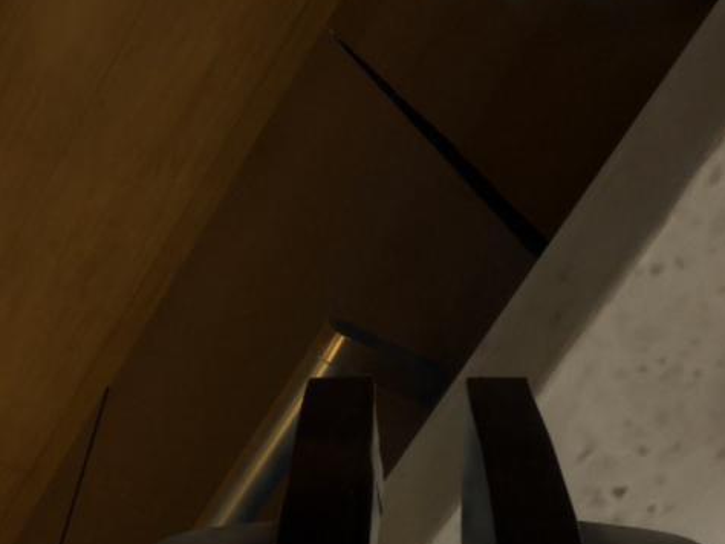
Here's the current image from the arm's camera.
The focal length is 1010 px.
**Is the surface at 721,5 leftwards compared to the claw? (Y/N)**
N

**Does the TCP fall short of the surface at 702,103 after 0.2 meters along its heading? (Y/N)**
N

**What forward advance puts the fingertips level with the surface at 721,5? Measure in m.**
About 0.108 meters.

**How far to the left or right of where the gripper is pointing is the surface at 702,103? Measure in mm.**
54 millimeters to the right.

